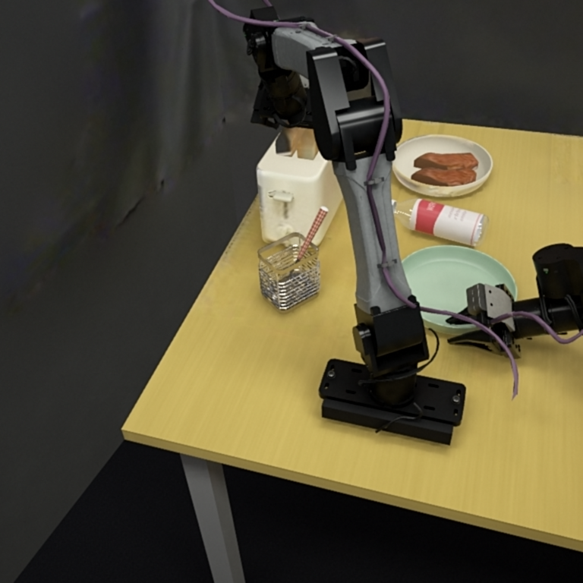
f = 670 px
The surface at [297, 38] is how far from the metal wire basket at [301, 295]?
1: 16.6 inches
2: 28.6 inches
3: 9.7 inches
1
The bottle at [453, 229] is how far from the surface at [397, 157]?
1: 18.4 inches
2: 29.3 inches
3: 46.5 inches
4: 11.6 inches
4
The surface at [461, 152] is how far from the surface at [272, 188]?
1: 12.9 inches
2: 20.3 inches
2
The surface at [282, 181] is how far from the surface at [517, 330]?
1: 9.8 inches
2: 33.7 inches
3: 18.1 inches
4: 5.3 inches
3
How far into the scene is the metal wire basket at [301, 295], counting from the camera?
1: 44.1 inches
2: 79.6 inches
1
